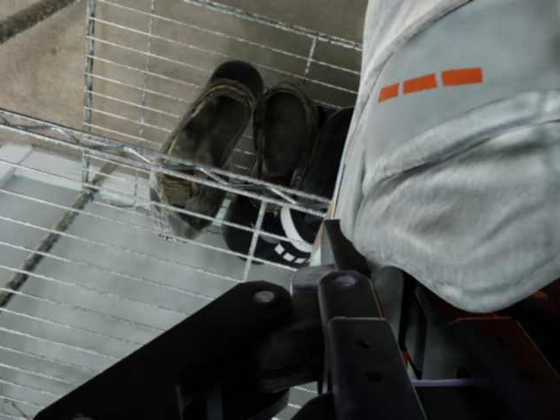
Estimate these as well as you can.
How far is the point at (x=268, y=3) to the metal wire shoe rack near (x=62, y=225) (centimetres)? Answer in JSON. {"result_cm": 49.7}
Between the dark brown shoe near (x=235, y=82) and the metal wire shoe rack near (x=62, y=225), which is further from where the shot was taken? Answer in JSON. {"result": "metal wire shoe rack"}
distance from camera to the point at (x=339, y=136) (centimetres)? Answer in JSON. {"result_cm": 84.7}
